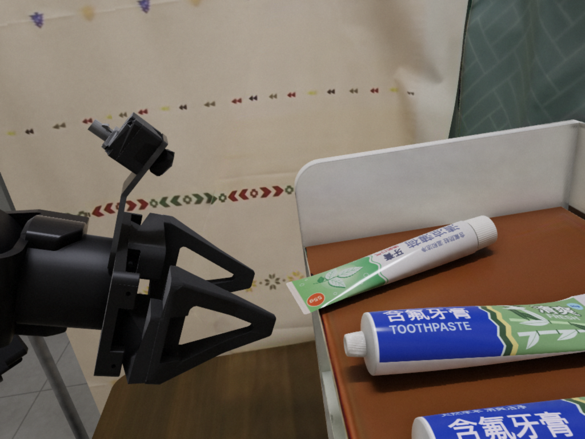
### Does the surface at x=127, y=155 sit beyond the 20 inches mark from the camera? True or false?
false

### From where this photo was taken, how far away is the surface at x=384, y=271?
12.9 inches

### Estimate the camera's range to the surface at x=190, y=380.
28.8 inches

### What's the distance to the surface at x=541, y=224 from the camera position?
15.4 inches

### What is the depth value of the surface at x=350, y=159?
15.1 inches

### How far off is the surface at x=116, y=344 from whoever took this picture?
10.7 inches

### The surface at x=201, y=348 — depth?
10.4 inches

